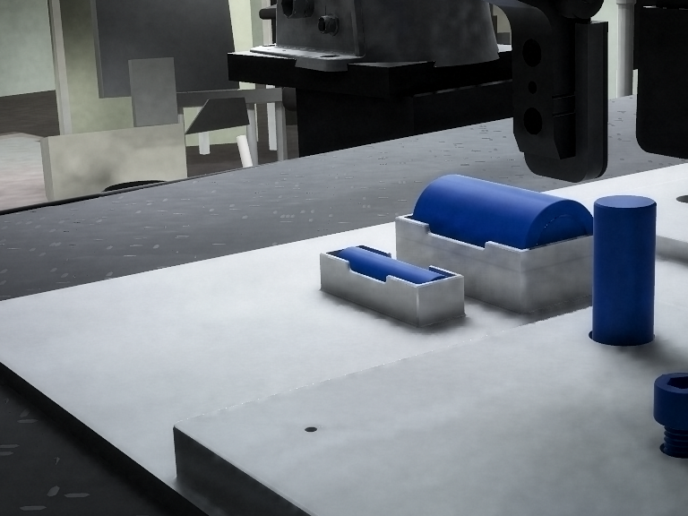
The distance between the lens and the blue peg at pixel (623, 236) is 0.31 m.
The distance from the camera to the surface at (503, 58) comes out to 1.02 m.
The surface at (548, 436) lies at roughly 0.26 m from the camera.
